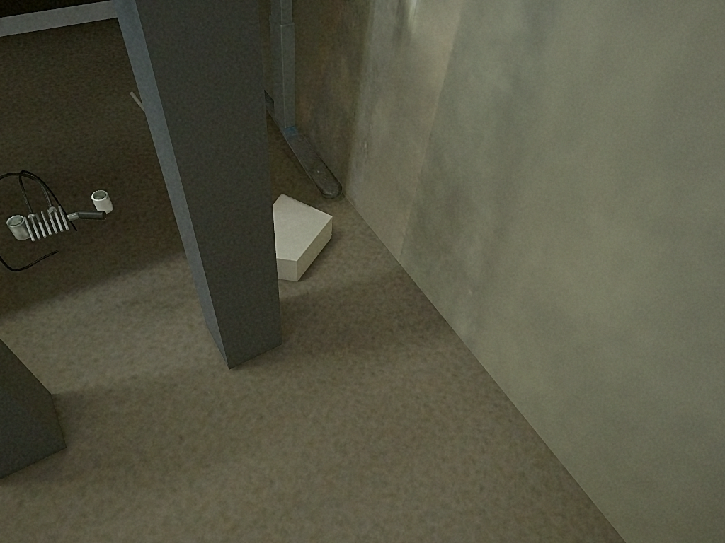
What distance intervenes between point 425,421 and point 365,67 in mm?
862

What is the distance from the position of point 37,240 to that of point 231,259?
809 millimetres

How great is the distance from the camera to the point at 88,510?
979 mm

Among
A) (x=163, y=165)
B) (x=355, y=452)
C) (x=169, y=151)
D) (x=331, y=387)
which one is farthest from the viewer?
(x=331, y=387)

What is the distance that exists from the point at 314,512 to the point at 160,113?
799mm

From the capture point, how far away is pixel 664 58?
635 millimetres

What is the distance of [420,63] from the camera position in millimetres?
1048

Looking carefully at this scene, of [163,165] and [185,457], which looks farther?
[185,457]

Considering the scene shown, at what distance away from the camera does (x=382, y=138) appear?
127.9 cm

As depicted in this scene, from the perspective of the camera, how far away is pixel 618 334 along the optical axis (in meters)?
0.852

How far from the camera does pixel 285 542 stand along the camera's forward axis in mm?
974

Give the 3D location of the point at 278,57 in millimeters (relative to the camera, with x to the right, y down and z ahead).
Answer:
(-259, -662, 1548)

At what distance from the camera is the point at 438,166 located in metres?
1.118

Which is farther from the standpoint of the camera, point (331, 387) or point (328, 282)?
point (328, 282)

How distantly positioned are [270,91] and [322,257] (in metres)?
0.764

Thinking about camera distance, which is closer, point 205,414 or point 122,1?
point 122,1

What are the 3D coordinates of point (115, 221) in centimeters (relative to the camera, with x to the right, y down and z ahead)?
(-71.3, -14.4, 144.7)

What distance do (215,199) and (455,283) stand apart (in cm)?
64.8

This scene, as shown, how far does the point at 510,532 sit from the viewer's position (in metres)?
1.021

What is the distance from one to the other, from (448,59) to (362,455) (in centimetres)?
84.0

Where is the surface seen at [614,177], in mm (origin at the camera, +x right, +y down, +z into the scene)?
(380, -142, 754)

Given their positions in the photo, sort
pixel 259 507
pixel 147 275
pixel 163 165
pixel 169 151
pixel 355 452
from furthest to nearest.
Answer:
pixel 147 275 → pixel 355 452 → pixel 259 507 → pixel 163 165 → pixel 169 151

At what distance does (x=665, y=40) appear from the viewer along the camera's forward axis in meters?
0.627
